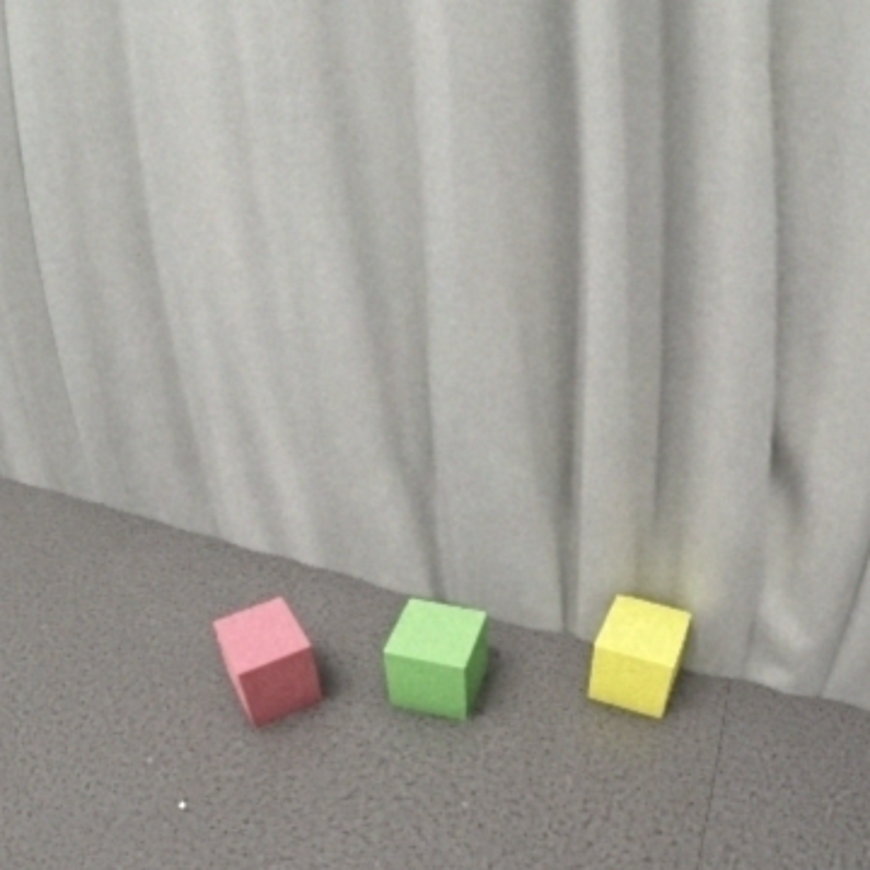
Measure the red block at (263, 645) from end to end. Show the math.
Physical span ≈ 7.7 cm
Edge pixels: (248, 609), (292, 713)
Span in pixels = √((292 − 248)² + (713 − 609)²) = 113 px
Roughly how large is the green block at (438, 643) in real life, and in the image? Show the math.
Physical span ≈ 7.4 cm
Edge pixels: (425, 712), (446, 604)
Span in pixels = √((446 − 425)² + (712 − 604)²) = 110 px
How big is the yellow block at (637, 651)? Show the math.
Physical span ≈ 7.3 cm
Edge pixels: (621, 707), (652, 604)
Span in pixels = √((652 − 621)² + (707 − 604)²) = 108 px
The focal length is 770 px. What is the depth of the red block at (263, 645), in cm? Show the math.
Distance from the camera = focal length × physical span ÷ span in pixels = 770 × 7.7 ÷ 113 = 52.5 cm
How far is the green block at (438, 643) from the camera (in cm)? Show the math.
Distance from the camera = focal length × physical span ÷ span in pixels = 770 × 7.4 ÷ 110 = 51.8 cm
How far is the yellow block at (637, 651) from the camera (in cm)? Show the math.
Distance from the camera = focal length × physical span ÷ span in pixels = 770 × 7.3 ÷ 108 = 52.0 cm
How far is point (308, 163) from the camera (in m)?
0.41
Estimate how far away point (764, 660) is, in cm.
51.3
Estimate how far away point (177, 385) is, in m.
0.56
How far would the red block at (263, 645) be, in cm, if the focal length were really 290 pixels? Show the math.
Distance from the camera = focal length × physical span ÷ span in pixels = 290 × 7.7 ÷ 113 = 19.8 cm
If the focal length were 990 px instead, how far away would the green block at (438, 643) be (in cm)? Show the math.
Distance from the camera = focal length × physical span ÷ span in pixels = 990 × 7.4 ÷ 110 = 66.6 cm
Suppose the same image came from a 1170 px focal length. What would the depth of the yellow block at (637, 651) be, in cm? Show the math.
Distance from the camera = focal length × physical span ÷ span in pixels = 1170 × 7.3 ÷ 108 = 79.1 cm
